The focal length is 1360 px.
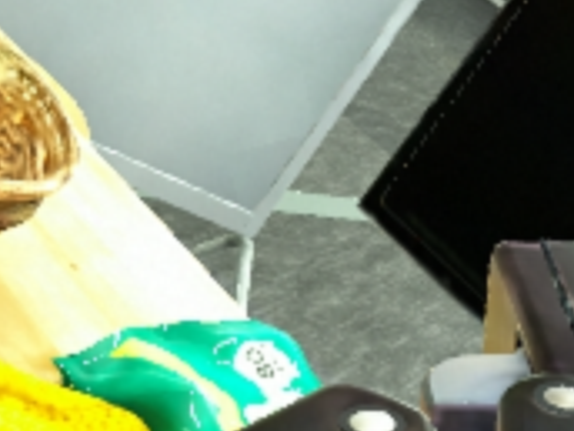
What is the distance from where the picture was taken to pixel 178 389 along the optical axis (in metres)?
0.587

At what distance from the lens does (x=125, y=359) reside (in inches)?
24.13

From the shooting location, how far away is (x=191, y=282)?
0.804 metres

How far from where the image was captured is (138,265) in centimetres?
78.0

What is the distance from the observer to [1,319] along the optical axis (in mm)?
647

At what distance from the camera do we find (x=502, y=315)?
16.1 centimetres

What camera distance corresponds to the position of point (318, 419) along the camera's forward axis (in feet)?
0.394
